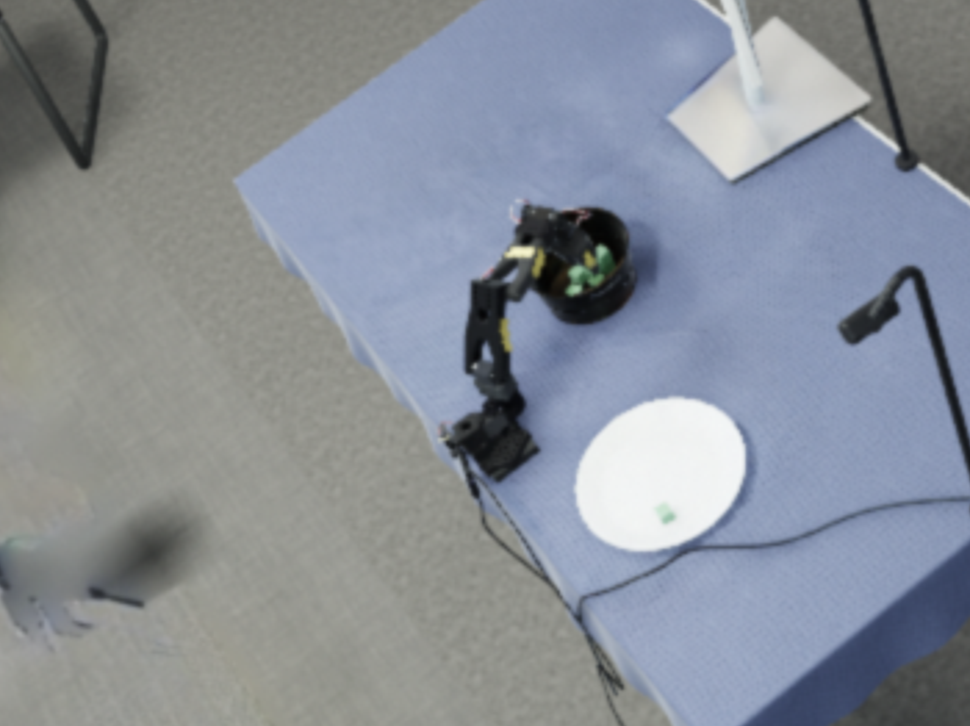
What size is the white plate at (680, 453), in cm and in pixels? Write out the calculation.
Real size ≈ 24.3 cm
Opposite edges: (582, 513), (739, 434)
Apparent size = sqrt((739 - 582)^2 + (513 - 434)^2) = 176 px
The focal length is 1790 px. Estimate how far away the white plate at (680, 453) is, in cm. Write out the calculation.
Depth = focal length * real size / apparent size = 1790 * 24.3 / 176 = 247.1 cm
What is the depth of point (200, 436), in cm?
382.7
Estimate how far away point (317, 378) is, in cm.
382.2
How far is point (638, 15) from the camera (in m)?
3.046
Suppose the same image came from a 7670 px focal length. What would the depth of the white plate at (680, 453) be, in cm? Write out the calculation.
Depth = focal length * real size / apparent size = 7670 * 24.3 / 176 = 1059.0 cm
